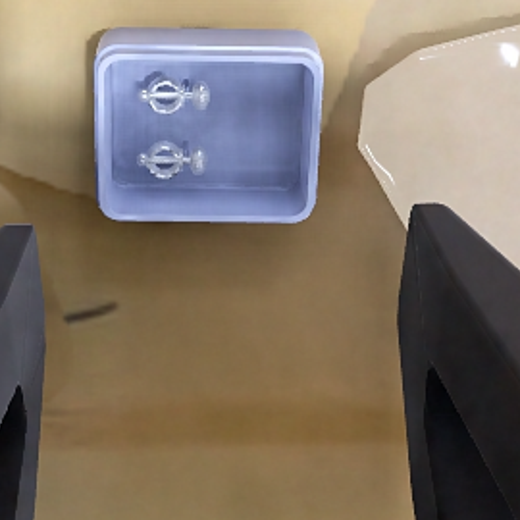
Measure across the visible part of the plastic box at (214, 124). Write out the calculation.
Physical size ≈ 2.4 cm
Edge pixels: (94, 123), (319, 126)
Apparent size = √((319 - 94)² + (126 - 123)²) = 225 px
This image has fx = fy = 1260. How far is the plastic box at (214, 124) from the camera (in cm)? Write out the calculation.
Depth = focal length · physical size / apparent size = 1260 · 2.4 / 225 = 13.4 cm
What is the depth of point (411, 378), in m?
0.111
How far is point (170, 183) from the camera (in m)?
0.148
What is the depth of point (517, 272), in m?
0.093
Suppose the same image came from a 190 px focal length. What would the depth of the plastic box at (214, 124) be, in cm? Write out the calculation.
Depth = focal length · physical size / apparent size = 190 · 2.4 / 225 = 2.0 cm
